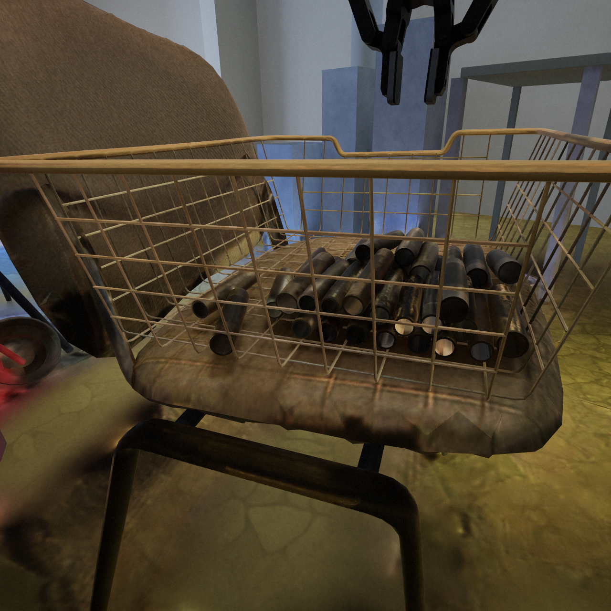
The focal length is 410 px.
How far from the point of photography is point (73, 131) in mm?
408

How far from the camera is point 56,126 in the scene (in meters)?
0.387

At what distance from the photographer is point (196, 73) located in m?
0.628

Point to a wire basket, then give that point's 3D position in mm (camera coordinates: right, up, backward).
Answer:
(353, 169), at (23, 63, -190)

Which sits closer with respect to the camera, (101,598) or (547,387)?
(547,387)

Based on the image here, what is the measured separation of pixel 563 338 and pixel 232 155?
563 millimetres

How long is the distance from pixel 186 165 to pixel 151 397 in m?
0.217

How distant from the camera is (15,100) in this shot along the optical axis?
13.78 inches

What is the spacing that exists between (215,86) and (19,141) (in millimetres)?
389

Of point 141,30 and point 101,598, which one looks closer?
point 101,598

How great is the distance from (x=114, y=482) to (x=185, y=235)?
26.8 centimetres

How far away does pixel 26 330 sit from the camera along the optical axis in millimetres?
1086

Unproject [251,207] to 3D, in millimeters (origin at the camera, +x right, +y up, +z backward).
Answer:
(-83, 150, -626)

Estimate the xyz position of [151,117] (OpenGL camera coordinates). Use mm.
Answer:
(-202, 247, -535)

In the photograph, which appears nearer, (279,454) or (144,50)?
(279,454)

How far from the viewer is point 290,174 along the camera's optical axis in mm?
203

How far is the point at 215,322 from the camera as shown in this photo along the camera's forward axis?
16.87 inches

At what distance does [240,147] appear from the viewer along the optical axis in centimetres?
68.0

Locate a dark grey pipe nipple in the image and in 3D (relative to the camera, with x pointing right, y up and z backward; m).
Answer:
[507,266], at (0.214, 0.042, -0.433)
